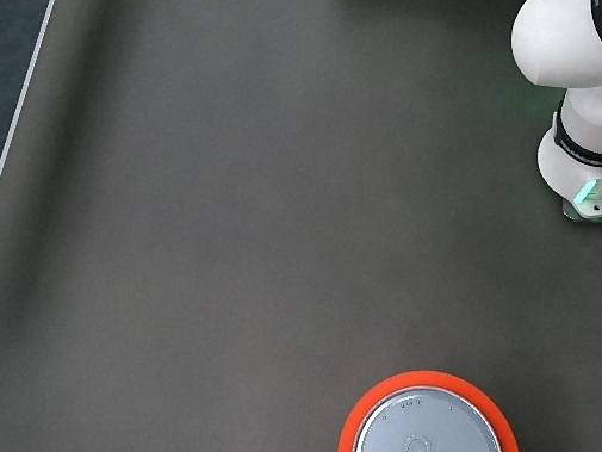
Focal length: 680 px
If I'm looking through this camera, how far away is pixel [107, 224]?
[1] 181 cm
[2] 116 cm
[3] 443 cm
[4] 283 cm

2

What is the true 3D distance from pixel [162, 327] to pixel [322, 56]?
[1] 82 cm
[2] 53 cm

2

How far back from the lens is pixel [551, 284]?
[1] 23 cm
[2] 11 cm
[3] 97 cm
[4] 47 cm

3

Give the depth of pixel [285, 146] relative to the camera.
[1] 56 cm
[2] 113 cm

2

